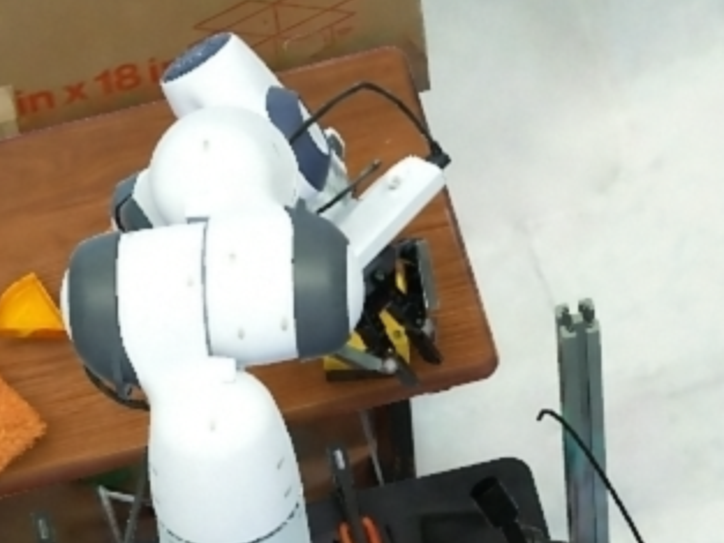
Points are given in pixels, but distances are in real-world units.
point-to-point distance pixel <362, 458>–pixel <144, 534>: 0.8 ft
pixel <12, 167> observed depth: 15.7 ft
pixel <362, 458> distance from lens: 17.7 ft
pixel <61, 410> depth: 15.2 ft
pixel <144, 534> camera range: 17.6 ft
